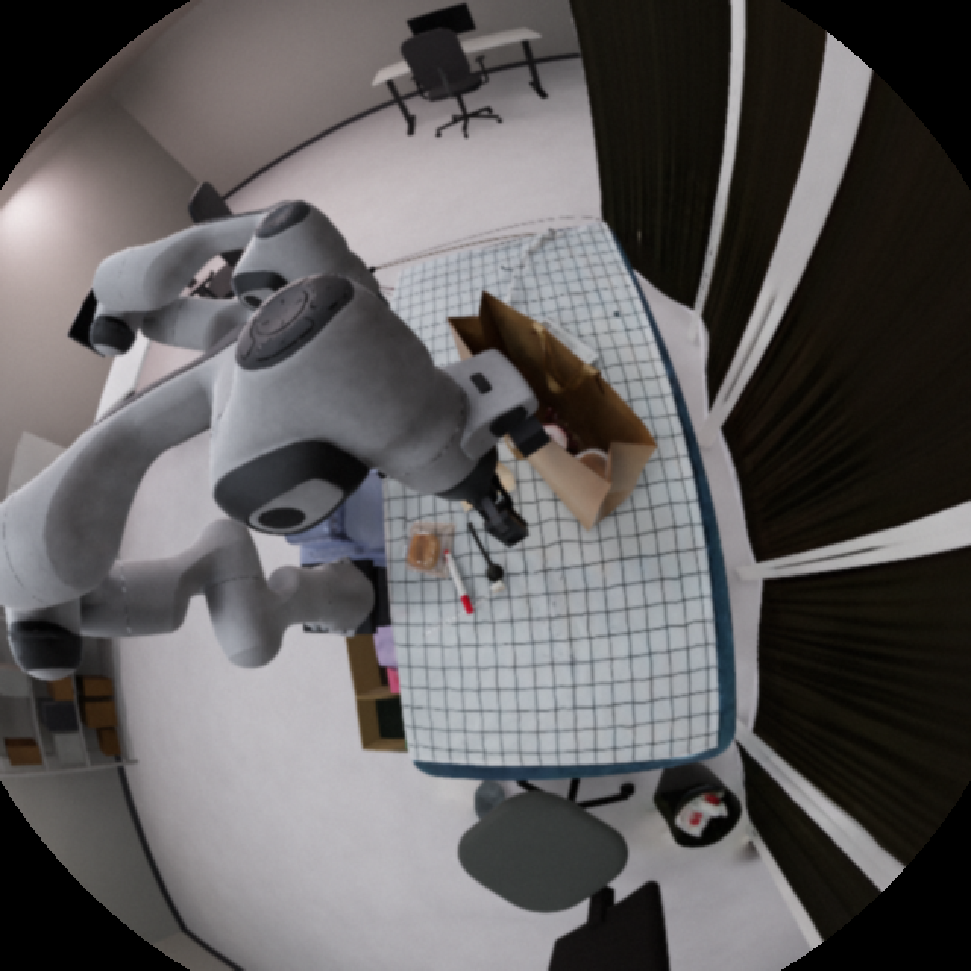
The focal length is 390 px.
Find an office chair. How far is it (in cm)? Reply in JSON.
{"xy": [545, 851], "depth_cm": 75.3}
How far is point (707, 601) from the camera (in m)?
0.65
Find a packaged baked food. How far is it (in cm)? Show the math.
Location: (433, 537)
Opposite edges: (422, 574), (437, 522)
Span in the image = √((437 - 422)² + (574 - 522)²) = 54 px
True span ≈ 11.7 cm
Distance = focal length · true span / span in the image = 390 · 11.7 / 54 = 84.5 cm
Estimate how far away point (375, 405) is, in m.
0.20
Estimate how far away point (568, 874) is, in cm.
70.9
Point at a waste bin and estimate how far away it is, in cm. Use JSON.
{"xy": [683, 779], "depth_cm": 89.7}
